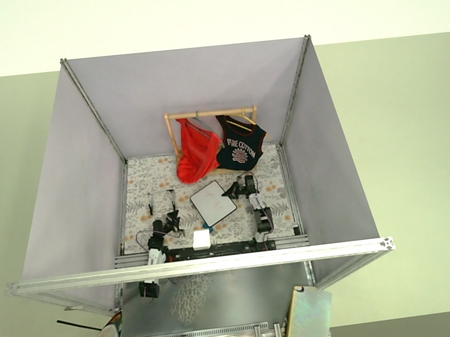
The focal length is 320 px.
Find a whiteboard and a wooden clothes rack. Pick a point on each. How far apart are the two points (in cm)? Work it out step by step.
Whiteboard: pixel (213, 201), depth ≈ 204.8 cm
Wooden clothes rack: pixel (178, 153), depth ≈ 221.9 cm
Offset in the image plane ≈ 39.6 cm
Depth offset = 221.9 − 204.8 = 17.1 cm
Total distance = √(offset in the image plane² + depth offset²) = √(39.6² + 17.1²) = 43.1 cm
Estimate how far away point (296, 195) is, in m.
2.275
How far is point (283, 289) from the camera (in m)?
1.941
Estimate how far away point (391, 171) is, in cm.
315.7
